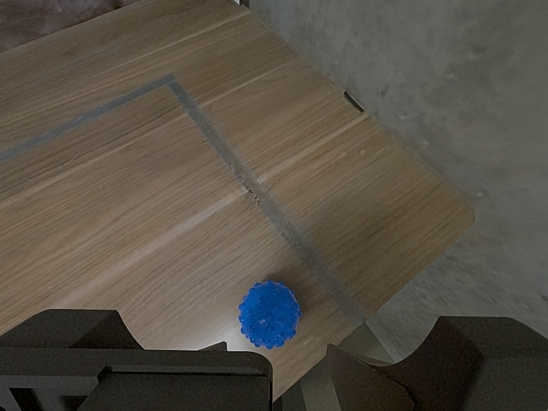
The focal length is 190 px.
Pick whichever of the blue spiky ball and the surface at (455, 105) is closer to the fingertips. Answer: the blue spiky ball
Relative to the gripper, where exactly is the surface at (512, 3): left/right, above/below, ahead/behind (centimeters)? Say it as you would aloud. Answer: right by nineteen centimetres; up by twenty-five centimetres; forward by ten centimetres
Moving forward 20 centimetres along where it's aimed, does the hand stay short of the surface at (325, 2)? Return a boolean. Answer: true
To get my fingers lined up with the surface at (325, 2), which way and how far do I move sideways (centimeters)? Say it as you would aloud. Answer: right by seven centimetres
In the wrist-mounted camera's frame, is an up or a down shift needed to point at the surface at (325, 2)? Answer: up
